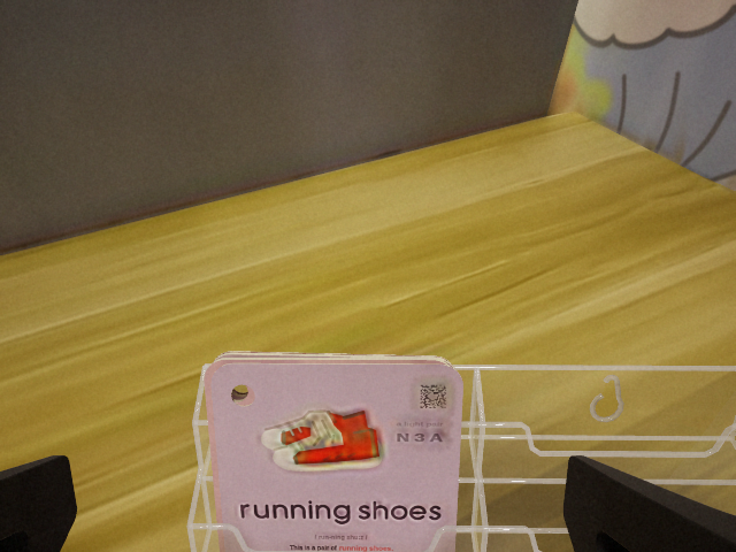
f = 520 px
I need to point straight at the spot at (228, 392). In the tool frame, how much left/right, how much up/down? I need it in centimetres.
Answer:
left 3.4 cm, down 1.0 cm
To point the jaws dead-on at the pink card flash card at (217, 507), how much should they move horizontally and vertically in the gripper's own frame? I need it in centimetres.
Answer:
left 4.1 cm, down 5.3 cm
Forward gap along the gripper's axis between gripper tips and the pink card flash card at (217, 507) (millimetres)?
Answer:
approximately 59 mm
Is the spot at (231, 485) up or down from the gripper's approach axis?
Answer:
down
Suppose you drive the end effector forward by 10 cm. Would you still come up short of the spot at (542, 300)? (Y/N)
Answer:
Y
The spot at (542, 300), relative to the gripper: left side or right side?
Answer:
right
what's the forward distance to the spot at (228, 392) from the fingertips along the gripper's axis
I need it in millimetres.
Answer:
approximately 58 mm
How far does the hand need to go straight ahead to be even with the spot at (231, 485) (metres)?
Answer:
approximately 0.058 m
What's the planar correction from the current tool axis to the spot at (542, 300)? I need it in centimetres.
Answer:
right 12.5 cm, down 3.7 cm
